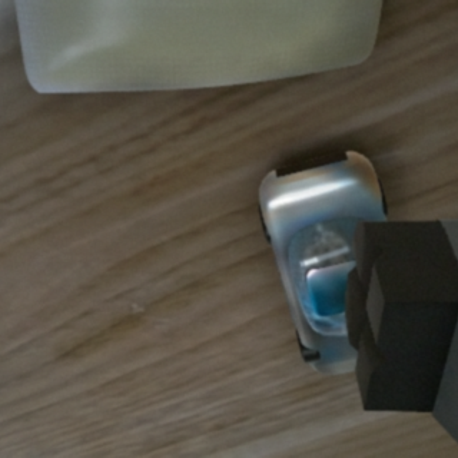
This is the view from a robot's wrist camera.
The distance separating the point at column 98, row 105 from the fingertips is 4.0 inches.
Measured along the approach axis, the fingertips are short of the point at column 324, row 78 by 3.8 inches.
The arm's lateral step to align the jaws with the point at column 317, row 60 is 1.3 inches right.
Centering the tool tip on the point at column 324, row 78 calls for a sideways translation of 1.5 inches right.
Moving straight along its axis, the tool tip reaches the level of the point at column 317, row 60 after 3.2 inches.
